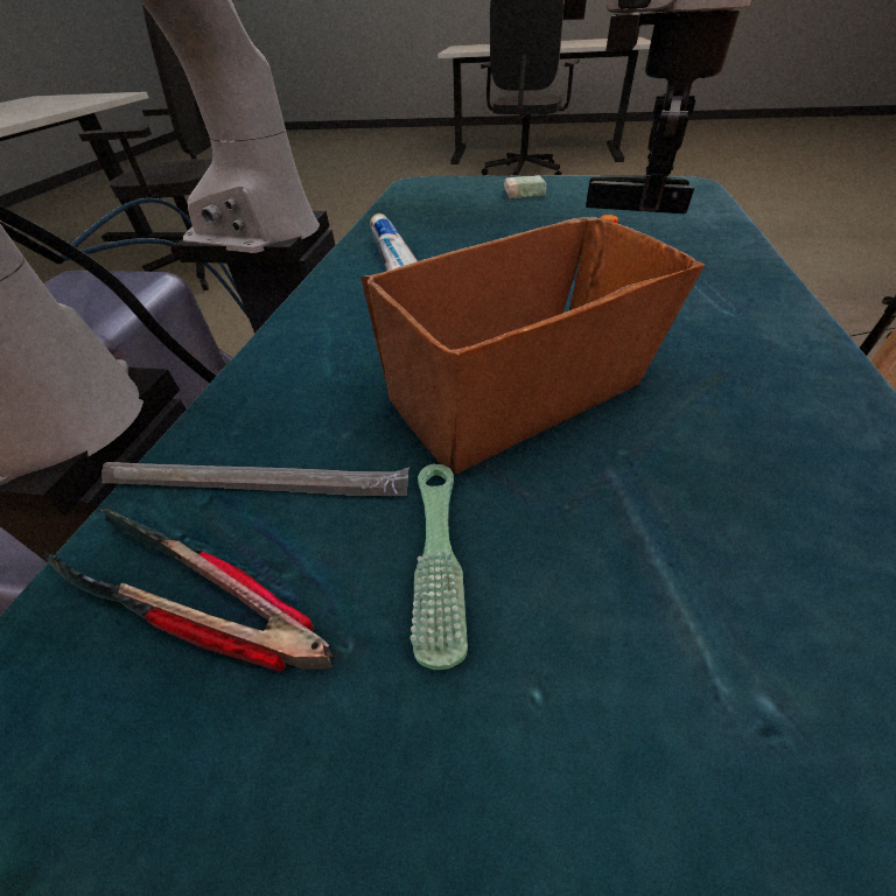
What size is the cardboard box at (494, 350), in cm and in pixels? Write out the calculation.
Physical size ≈ 27.0 cm
Opposite edges: (385, 382), (687, 296)
Size in pixels = sqrt((687 - 385)^2 + (382 - 296)^2) = 314 px
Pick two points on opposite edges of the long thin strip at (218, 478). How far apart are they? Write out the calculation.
Physical size ≈ 27.0 cm
Opposite edges: (101, 476), (408, 482)
Size in pixels = sqrt((408 - 101)^2 + (482 - 476)^2) = 307 px
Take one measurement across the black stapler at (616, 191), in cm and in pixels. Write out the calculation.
Physical size ≈ 6.4 cm
Opposite edges: (588, 189), (642, 193)
Size in pixels = sqrt((642 - 588)^2 + (193 - 189)^2) = 54 px
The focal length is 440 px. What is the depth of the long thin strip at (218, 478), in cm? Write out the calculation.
Distance from the camera = focal length * physical size / size in pixels = 440 * 27.0 / 307 = 38.7 cm
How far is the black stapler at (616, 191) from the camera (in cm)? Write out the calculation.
Distance from the camera = focal length * physical size / size in pixels = 440 * 6.4 / 54 = 52.1 cm
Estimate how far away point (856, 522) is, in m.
0.331
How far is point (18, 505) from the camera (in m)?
0.369
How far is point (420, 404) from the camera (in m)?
0.366
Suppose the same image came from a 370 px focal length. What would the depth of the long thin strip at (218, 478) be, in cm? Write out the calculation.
Distance from the camera = focal length * physical size / size in pixels = 370 * 27.0 / 307 = 32.5 cm
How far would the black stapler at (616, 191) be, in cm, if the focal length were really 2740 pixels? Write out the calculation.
Distance from the camera = focal length * physical size / size in pixels = 2740 * 6.4 / 54 = 324.7 cm
